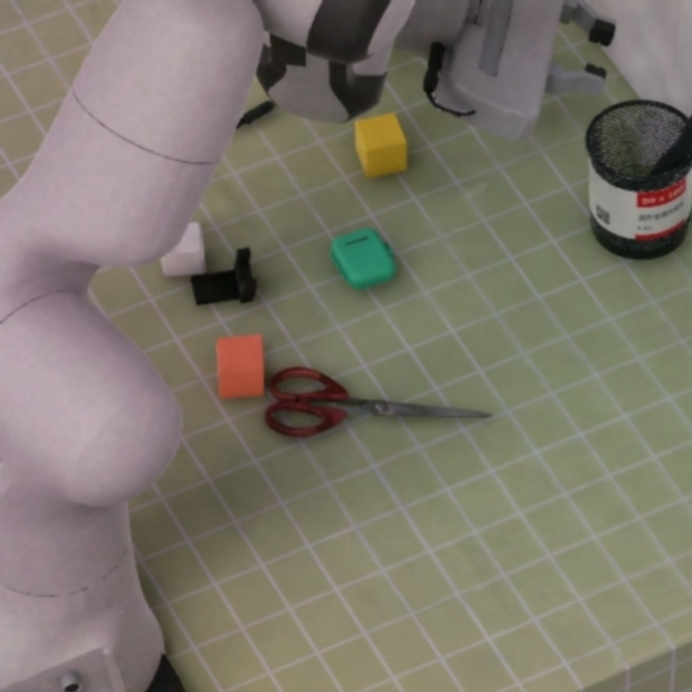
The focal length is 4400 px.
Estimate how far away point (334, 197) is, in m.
3.57
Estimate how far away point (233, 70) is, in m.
2.86
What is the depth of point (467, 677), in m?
3.25
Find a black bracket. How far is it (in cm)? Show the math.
Pixel: (236, 284)
Opposite edges: (192, 286), (252, 274)
Span in pixels = √((252 − 192)² + (286 − 274)²) = 61 px
Actual span ≈ 4.9 cm
Distance = focal length × actual span ÷ span in pixels = 4400 × 4.9 ÷ 61 = 353.4 cm
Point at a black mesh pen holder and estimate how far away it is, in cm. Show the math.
Pixel: (648, 230)
Opposite edges: (642, 100), (642, 259)
Span in pixels = 259 − 100 = 159 px
Actual span ≈ 12.7 cm
Distance = focal length × actual span ÷ span in pixels = 4400 × 12.7 ÷ 159 = 351.4 cm
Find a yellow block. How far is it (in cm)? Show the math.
Pixel: (379, 140)
Opposite edges: (375, 116), (387, 174)
Span in pixels = √((387 − 375)² + (174 − 116)²) = 59 px
Actual span ≈ 4.8 cm
Distance = focal length × actual span ÷ span in pixels = 4400 × 4.8 ÷ 59 = 358.0 cm
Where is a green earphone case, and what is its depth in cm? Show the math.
Pixel: (364, 257)
Opposite edges: (337, 267), (390, 249)
Span in pixels = √((390 − 337)² + (267 − 249)²) = 56 px
Actual span ≈ 4.5 cm
Distance = focal length × actual span ÷ span in pixels = 4400 × 4.5 ÷ 56 = 353.6 cm
